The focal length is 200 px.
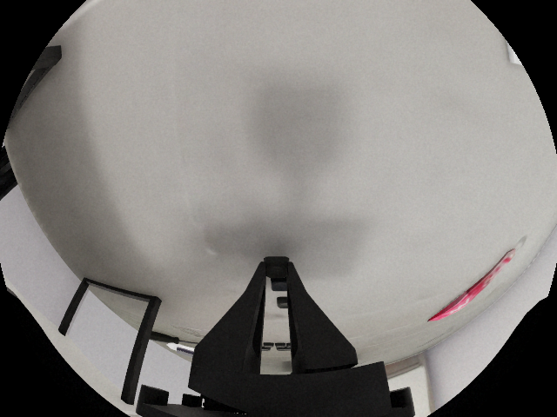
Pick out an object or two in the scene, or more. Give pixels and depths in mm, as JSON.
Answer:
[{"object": "red wrapper", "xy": [459, 301], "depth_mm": 231}, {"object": "dark grey keycap", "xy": [274, 268], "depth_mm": 123}, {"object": "black screwdriver", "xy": [157, 336], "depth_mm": 303}]

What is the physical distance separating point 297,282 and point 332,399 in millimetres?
64

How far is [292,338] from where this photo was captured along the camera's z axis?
0.323 ft

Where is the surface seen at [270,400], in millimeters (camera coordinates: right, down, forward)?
(-3, 62, 42)

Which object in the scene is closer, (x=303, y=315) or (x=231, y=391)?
(x=231, y=391)

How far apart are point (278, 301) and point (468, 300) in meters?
0.398

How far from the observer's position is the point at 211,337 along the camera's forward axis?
0.060 meters

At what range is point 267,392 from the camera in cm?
4.3

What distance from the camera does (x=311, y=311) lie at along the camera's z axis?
7.7cm

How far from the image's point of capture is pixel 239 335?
0.206 ft

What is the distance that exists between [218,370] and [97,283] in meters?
0.309

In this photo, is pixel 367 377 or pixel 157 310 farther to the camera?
pixel 157 310

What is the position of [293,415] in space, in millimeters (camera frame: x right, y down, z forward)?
(5, 66, 37)

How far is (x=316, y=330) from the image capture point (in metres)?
0.065

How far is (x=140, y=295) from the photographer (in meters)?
0.193

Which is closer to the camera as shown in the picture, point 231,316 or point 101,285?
point 231,316

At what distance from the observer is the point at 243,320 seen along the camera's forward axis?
2.81 inches
